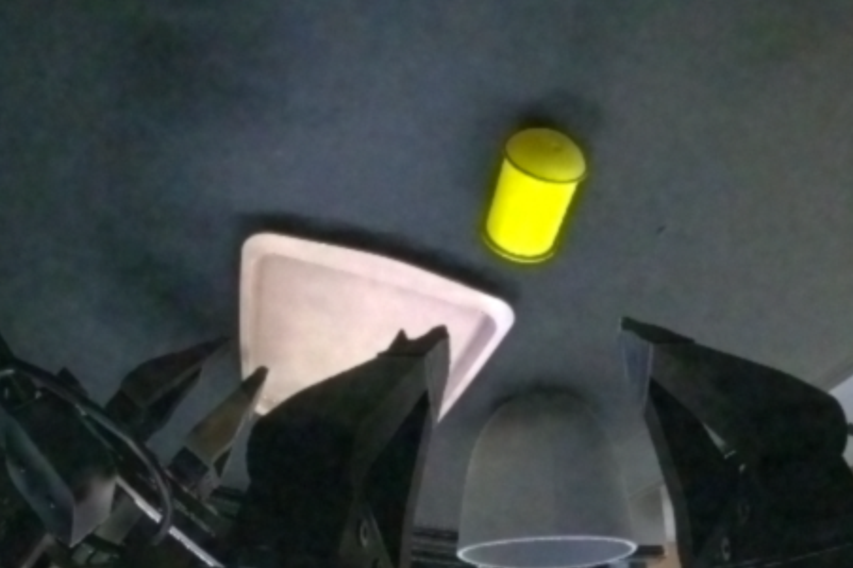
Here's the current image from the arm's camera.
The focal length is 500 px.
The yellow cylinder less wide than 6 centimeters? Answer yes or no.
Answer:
Yes
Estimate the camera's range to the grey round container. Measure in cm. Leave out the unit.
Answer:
27.7
